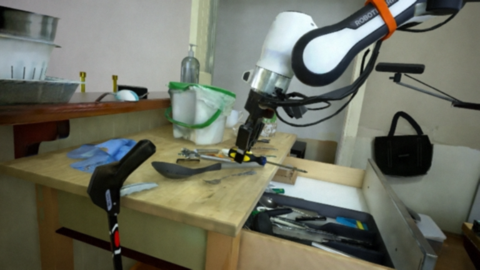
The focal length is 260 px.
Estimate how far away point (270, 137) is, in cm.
132.8
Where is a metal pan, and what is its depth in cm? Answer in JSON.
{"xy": [39, 91], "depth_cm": 61.9}
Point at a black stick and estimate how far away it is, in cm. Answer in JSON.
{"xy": [109, 189], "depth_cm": 52.9}
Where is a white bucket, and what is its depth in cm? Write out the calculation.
Position in the image: (202, 110)
Edges: (196, 144), (201, 84)
Span in the image = √((201 - 196)² + (144 - 84)²) = 60 px
True span ≈ 23.5 cm
Depth = focal length × true span / span in the image = 260 × 23.5 / 60 = 101.8 cm
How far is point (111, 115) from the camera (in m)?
1.08
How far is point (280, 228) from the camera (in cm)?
80.5
